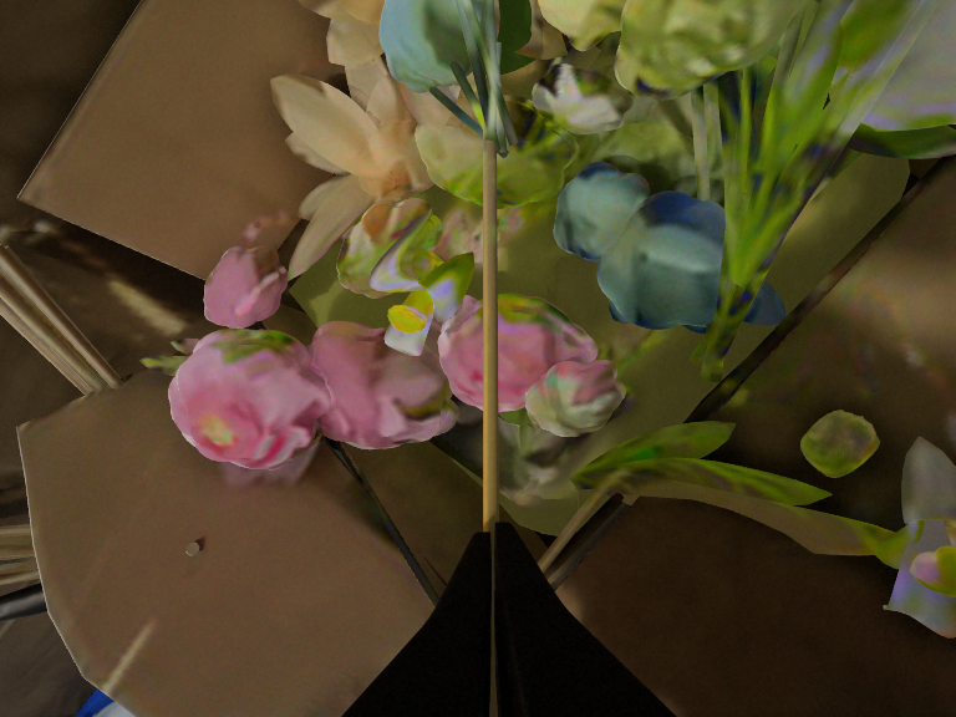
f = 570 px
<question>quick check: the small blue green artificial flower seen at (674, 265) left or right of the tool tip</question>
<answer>I'm going with right.</answer>
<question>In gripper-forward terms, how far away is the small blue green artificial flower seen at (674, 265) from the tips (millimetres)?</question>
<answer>Looks like 49 millimetres.</answer>
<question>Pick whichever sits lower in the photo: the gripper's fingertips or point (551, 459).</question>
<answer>The gripper's fingertips are lower in the photo.</answer>
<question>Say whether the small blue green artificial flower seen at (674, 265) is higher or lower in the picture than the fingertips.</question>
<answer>The small blue green artificial flower seen at (674, 265) is higher in the picture.</answer>
